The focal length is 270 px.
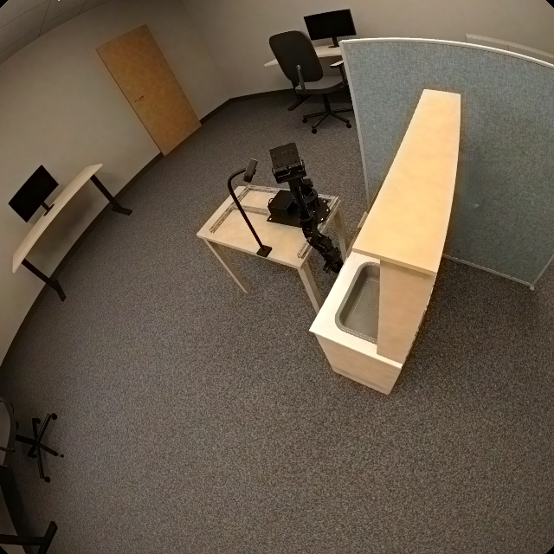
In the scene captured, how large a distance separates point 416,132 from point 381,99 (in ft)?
1.794

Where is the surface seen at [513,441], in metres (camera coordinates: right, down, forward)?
(1.021, 0.711, 0.659)

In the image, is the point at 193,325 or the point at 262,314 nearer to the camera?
the point at 262,314

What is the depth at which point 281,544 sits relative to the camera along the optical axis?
29.08 inches

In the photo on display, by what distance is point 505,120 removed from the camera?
0.549m

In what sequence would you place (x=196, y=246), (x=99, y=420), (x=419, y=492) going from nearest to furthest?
(x=419, y=492)
(x=99, y=420)
(x=196, y=246)

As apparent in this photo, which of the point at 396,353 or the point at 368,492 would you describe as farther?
the point at 368,492

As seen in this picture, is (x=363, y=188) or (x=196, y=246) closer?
(x=363, y=188)

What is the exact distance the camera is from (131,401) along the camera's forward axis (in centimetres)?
138.5

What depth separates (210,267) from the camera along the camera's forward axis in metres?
1.799

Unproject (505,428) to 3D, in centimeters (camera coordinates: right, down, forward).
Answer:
(98.7, 65.3, 71.5)

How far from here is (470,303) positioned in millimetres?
1089

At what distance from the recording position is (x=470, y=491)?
0.629 m

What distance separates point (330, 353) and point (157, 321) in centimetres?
127.3

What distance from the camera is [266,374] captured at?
1.253m

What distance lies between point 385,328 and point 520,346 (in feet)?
3.466

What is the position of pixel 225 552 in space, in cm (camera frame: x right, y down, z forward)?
(-24.2, 129.7, 75.1)

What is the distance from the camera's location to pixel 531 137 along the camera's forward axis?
51.7cm

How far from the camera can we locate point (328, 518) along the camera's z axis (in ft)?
2.539

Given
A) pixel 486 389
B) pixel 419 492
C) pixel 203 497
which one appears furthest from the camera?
pixel 203 497

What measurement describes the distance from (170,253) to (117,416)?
4.345 ft

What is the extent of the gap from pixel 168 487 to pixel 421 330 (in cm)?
153.1

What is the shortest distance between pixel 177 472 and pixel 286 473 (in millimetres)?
598
